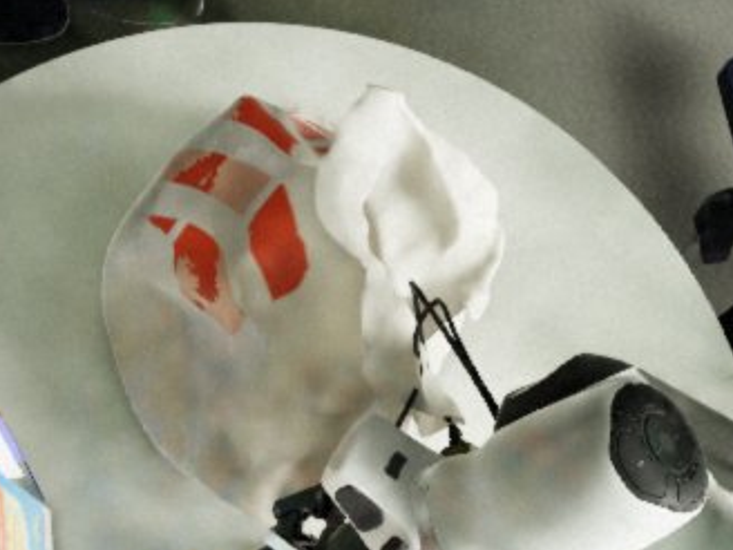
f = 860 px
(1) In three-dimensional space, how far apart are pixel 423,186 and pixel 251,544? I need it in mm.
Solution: 332 mm.
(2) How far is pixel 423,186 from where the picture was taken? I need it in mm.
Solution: 742 mm.
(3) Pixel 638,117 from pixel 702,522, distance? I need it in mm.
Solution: 1962 mm.
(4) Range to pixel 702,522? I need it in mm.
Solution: 523 mm.
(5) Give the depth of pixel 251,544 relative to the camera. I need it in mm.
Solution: 723 mm.
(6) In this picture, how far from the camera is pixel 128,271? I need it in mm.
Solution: 729 mm.
